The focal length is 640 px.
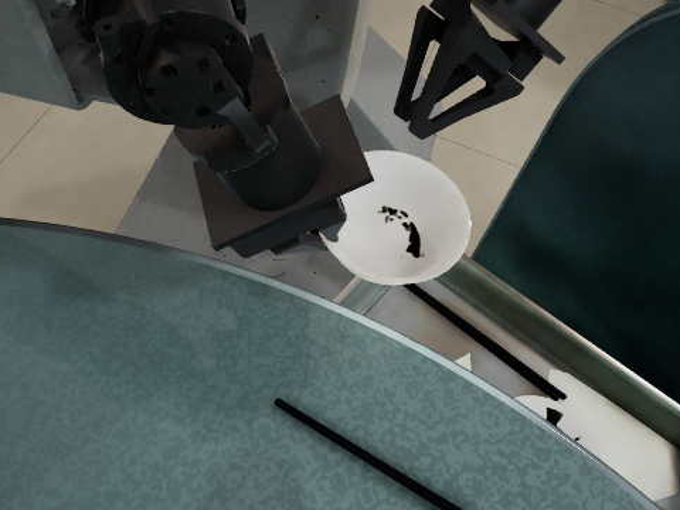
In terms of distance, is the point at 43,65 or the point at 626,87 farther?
the point at 626,87

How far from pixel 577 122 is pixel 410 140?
0.45 metres

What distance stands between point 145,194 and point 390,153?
767mm

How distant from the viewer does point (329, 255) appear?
1142mm

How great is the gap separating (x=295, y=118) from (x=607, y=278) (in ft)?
1.88

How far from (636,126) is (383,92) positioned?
1.744 feet

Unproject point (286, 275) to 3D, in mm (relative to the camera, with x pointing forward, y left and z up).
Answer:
(1109, 92, -36)

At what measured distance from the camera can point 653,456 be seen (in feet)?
2.66

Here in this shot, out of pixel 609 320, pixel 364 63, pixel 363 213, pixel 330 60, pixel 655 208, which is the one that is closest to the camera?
pixel 363 213

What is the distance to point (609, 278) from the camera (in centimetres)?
77.9

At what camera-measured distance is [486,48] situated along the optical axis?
0.42m

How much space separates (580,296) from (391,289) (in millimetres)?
244

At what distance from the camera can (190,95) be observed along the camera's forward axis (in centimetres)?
26.1

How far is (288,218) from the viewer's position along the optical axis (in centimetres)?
37.0

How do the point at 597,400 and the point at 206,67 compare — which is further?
the point at 597,400

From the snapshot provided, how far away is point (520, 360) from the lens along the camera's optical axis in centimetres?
86.0

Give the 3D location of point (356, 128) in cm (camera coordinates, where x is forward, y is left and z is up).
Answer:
(109.8, -2.8, 21.8)

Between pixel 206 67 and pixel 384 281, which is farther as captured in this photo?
pixel 384 281

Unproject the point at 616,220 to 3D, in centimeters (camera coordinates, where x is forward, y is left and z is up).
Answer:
(73.4, -31.5, 3.9)

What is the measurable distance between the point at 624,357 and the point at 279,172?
65.1 centimetres

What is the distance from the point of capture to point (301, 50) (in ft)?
2.45

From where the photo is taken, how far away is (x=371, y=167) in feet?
1.65

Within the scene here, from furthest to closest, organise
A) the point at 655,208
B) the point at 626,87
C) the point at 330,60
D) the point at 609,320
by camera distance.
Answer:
the point at 609,320 → the point at 330,60 → the point at 655,208 → the point at 626,87
